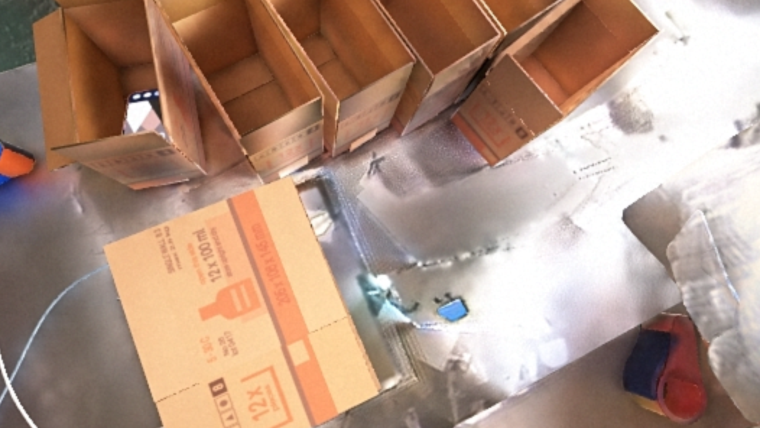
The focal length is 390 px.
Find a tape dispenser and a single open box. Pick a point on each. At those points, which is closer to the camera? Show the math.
Tape dispenser: at (682, 395), depth ≈ 64.5 cm
Single open box: at (517, 78), depth ≈ 49.8 cm
Comparison: 49.8 < 64.5
Closer: single open box
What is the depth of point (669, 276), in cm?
67.0
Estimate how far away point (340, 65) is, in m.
0.680
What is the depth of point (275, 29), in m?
0.477
